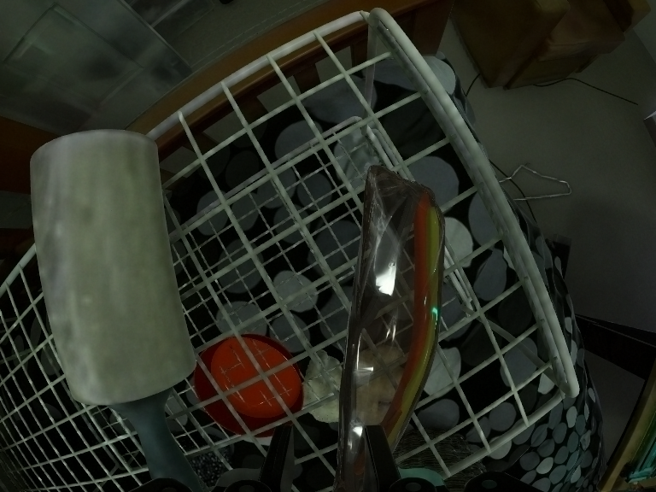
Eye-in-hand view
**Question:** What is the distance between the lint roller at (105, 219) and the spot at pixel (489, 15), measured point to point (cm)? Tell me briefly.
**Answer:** Approximately 128 cm.

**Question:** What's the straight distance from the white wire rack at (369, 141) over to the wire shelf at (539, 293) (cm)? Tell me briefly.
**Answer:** Estimated: 24 cm.

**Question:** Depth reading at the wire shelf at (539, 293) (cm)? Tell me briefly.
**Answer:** Roughly 13 cm from the viewpoint.

